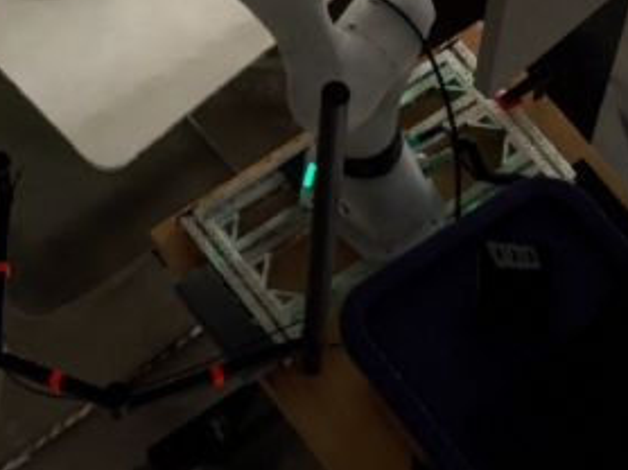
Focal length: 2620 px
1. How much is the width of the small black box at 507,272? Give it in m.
I'd say 0.10 metres.
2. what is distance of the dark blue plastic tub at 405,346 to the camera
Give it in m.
About 3.48 metres.
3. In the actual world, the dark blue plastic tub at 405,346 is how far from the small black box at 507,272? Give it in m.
It's about 0.17 metres.
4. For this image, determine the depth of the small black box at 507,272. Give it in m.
It's about 3.48 metres away.
